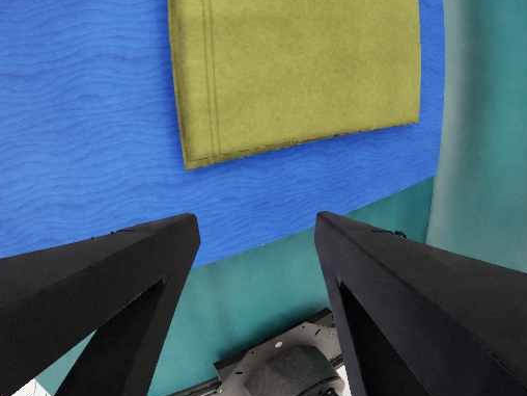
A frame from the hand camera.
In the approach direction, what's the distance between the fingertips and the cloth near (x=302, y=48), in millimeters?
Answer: 126 mm in the pointing direction.
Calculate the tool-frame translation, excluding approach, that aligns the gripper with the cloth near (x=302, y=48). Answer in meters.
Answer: Shift 0.024 m to the right and 0.048 m up.
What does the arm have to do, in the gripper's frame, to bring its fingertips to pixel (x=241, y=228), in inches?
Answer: Measured from the fingertips in the gripper's own frame, pixel (x=241, y=228) lies 0.7 in to the left, 3.1 in down and 4.1 in forward.
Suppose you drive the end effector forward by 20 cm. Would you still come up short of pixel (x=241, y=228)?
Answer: nope
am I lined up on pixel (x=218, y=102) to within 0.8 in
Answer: nope
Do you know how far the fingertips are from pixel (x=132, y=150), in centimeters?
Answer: approx 11.0 cm
